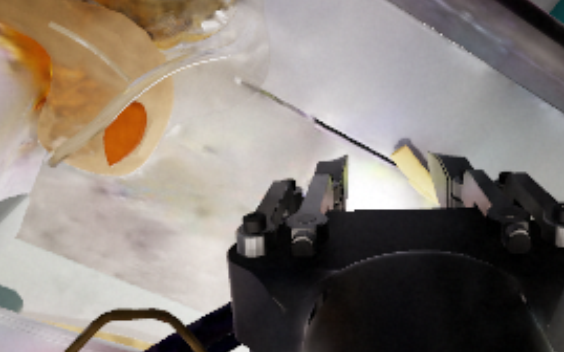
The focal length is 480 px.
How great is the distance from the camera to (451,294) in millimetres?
78

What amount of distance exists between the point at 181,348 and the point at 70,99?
0.512 ft

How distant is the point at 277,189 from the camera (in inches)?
5.92

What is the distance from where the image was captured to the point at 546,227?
0.366 ft

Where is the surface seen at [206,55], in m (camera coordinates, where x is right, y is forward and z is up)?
(-0.037, 0.248, 0.061)

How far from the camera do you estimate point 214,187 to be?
315mm

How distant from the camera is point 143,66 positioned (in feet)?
0.842

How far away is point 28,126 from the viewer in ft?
0.945

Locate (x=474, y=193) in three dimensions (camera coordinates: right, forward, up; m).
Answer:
(0.058, 0.140, -0.005)

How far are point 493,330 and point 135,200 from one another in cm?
28.5

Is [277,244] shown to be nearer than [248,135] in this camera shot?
Yes

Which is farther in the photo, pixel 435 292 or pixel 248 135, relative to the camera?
pixel 248 135

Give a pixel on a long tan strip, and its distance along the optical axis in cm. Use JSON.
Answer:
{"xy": [405, 164], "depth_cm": 28.3}

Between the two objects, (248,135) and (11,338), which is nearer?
(11,338)

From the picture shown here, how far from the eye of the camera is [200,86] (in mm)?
277

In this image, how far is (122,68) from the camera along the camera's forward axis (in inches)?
10.19

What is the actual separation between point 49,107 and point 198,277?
14.9 cm

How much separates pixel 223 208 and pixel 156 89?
9.2 cm
